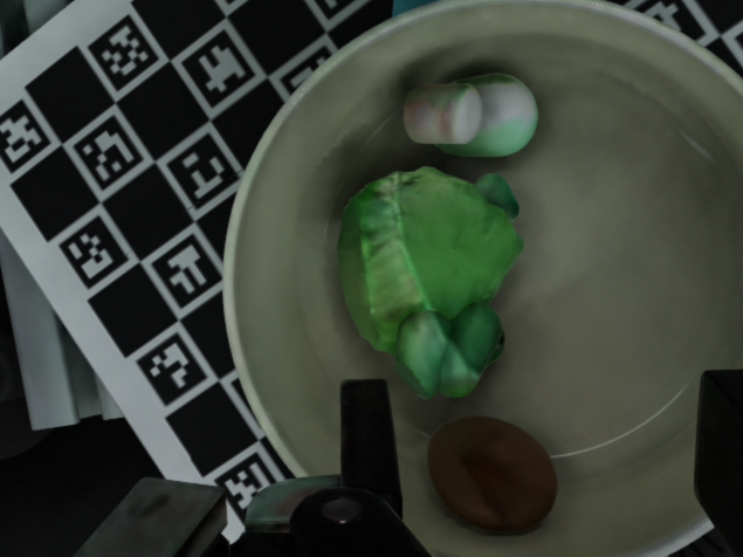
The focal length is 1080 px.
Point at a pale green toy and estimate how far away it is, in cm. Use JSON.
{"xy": [455, 110], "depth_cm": 24.9}
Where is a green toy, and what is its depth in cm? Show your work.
Position in the image: (393, 276)
Endpoints: (415, 392), (438, 169)
Apparent span = sqrt((438 - 415)^2 + (392 - 169)^2) = 224 px
Real span ≈ 5.4 cm
Distance = focal length * real span / apparent span = 1080 * 5.4 / 224 = 26.0 cm
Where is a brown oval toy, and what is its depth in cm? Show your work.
Position in the image: (506, 499)
Endpoints: (425, 452), (556, 495)
Apparent span = sqrt((556 - 425)^2 + (495 - 452)^2) = 138 px
Real span ≈ 3.3 cm
Distance = focal length * real span / apparent span = 1080 * 3.3 / 138 = 25.8 cm
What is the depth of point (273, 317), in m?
0.261
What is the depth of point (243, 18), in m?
0.293
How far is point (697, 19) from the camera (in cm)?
26.9
